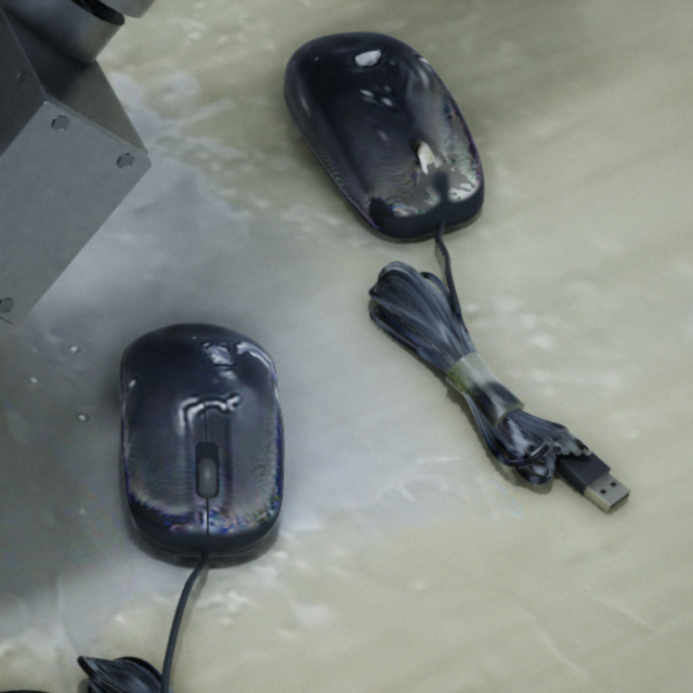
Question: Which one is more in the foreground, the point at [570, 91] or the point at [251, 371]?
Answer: the point at [251, 371]

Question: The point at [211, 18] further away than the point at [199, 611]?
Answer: yes

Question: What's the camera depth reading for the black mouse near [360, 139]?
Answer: about 1.020 m

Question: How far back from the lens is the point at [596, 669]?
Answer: about 0.894 m

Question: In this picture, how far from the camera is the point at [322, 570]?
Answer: about 0.909 m

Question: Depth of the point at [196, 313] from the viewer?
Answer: about 0.985 m

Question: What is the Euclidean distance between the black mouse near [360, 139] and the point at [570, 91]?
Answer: about 0.126 m

